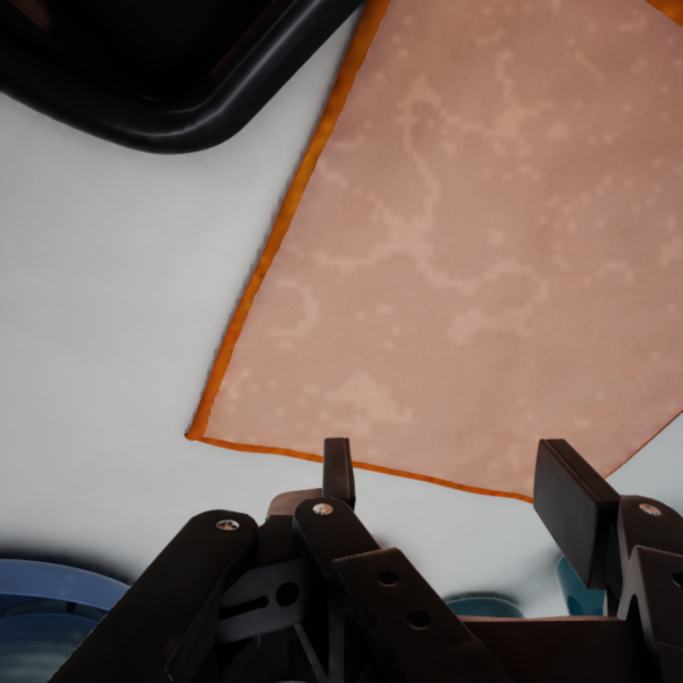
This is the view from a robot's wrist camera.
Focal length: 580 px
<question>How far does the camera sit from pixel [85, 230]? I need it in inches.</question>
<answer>9.2 inches</answer>
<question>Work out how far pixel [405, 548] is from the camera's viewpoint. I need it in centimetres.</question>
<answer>44.3 centimetres</answer>
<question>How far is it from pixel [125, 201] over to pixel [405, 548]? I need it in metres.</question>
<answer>0.331 metres</answer>
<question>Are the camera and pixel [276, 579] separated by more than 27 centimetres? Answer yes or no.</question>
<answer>no</answer>
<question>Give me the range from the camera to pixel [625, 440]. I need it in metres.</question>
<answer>0.370 metres</answer>
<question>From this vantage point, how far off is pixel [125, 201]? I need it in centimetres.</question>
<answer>22.7 centimetres</answer>
